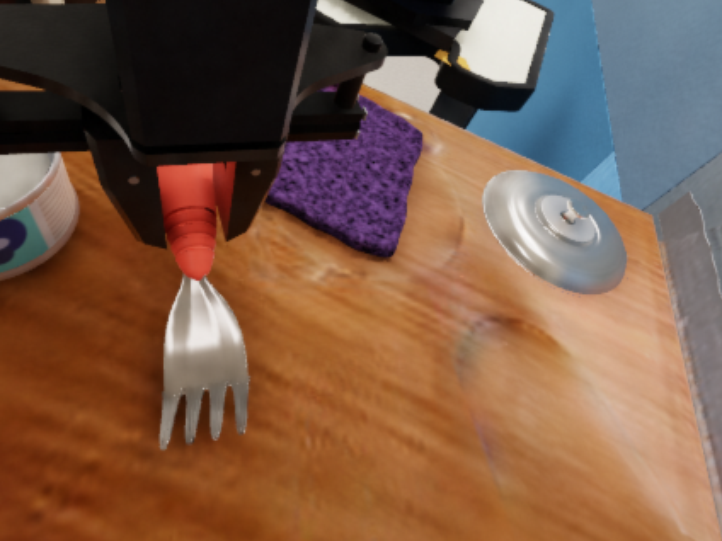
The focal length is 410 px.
How far back from the lens is the silver lid seen at (x=552, y=237)? In mm, please. Answer in JSON. Answer: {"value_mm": 240}
Give me the depth of the fork seen at (x=210, y=330). In mm, please. Answer in JSON. Answer: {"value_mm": 131}
Is it point (x=472, y=247) or point (x=613, y=511) that's farther from the camera? Answer in JSON. Answer: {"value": "point (x=472, y=247)"}
Measured from the camera, is point (x=314, y=514) farther than point (x=528, y=429)? Answer in JSON. Answer: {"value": false}
is the camera less than 200 millimeters away from point (x=269, y=446)
Answer in JSON. Answer: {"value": true}
the depth at point (x=429, y=179)? In mm, please. Answer in JSON. Answer: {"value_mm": 247}
Estimate depth: point (x=513, y=453). In mm, please. Answer in JSON. Answer: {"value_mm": 168}
